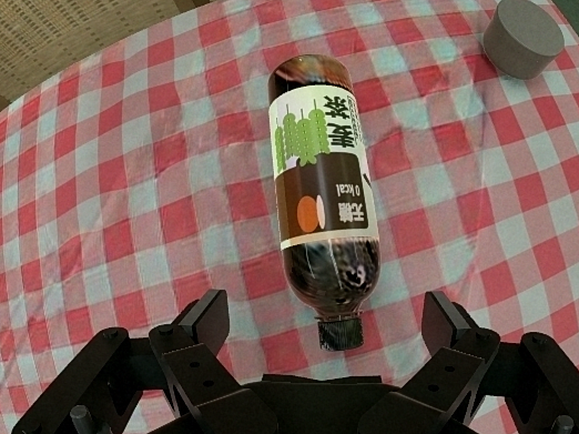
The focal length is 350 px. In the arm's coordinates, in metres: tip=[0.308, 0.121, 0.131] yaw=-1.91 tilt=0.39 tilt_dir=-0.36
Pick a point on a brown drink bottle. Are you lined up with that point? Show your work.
Brown drink bottle: pixel (328, 115)
Where the gripper would land: (325, 302)
Error right in the picture ≈ 0.001 m
Error up in the picture ≈ 0.115 m
Picture right, in the arm's axes = (cos(yaw), sin(yaw)) = (cos(-1.91), sin(-1.91)) = (-0.333, -0.943)
Picture up, in the arm's axes = (-sin(yaw), cos(yaw)) = (0.943, -0.333)
Move = error right · picture right + error up · picture up = 0.001 · (-0.333, -0.943) + 0.115 · (0.943, -0.333) = (0.108, -0.039) m
Goal = tip + move = (0.308, 0.121) + (0.108, -0.039) = (0.416, 0.082) m
Length of the move = √(0.108² + (-0.039)²) = 0.115 m
Lined up (within 0.02 m)? 0.115 ≥ 0.02, so no
